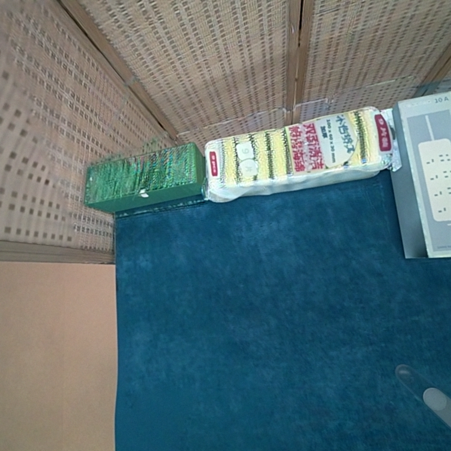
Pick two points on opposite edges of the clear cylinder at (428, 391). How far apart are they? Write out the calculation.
Physical size ~ 2.0 cm
Opposite edges: (420, 401), (435, 385)
Size in the image = sqrt((435 - 420)**2 + (401 - 385)**2) = 22 px
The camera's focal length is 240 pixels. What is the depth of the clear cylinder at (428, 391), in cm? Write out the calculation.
Distance from the camera = focal length * physical size / size in the image = 240 * 2.0 / 22 = 21.8 cm
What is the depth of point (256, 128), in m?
1.025
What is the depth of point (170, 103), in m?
0.749
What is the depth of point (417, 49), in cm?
75.6
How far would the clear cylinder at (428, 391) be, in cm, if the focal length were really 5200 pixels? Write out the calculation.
Distance from the camera = focal length * physical size / size in the image = 5200 * 2.0 / 22 = 472.7 cm
